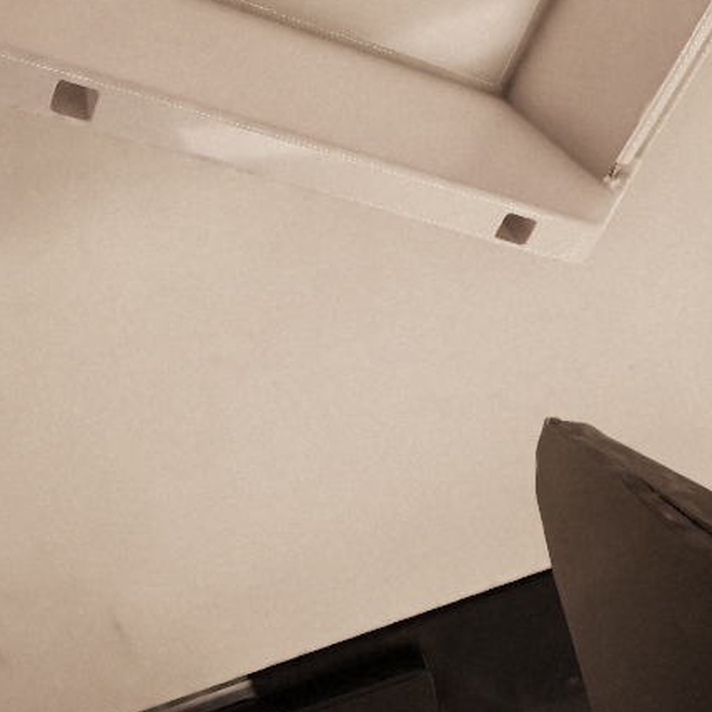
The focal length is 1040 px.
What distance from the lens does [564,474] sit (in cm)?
14.1

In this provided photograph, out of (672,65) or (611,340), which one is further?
(611,340)

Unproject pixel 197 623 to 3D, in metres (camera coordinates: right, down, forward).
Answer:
(-0.056, 0.093, 0.364)

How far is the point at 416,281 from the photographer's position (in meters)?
0.306

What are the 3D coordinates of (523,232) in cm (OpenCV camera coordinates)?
(3.3, -2.5, 21.0)

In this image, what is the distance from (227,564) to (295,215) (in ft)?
0.433

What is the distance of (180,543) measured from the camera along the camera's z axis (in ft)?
1.116

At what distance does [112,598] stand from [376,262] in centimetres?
14.7

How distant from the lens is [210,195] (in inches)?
10.66

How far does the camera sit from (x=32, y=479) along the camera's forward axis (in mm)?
309

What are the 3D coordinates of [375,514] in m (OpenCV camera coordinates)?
(0.006, 0.053, 0.357)

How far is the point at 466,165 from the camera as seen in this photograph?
0.209 metres

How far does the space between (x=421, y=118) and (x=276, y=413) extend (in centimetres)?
12.4

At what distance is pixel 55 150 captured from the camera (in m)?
0.251

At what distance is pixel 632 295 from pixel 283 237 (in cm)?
11.6

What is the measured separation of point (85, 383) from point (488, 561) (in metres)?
0.169

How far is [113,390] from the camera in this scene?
298 millimetres

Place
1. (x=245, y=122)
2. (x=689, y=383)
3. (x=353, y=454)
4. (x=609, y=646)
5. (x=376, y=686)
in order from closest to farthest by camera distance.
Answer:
(x=609, y=646)
(x=245, y=122)
(x=353, y=454)
(x=689, y=383)
(x=376, y=686)

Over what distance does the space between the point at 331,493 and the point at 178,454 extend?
0.182ft

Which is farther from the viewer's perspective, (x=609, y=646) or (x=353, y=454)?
(x=353, y=454)

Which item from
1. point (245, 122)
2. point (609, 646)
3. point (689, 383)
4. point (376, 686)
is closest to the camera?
point (609, 646)

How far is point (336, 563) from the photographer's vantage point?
36.6cm
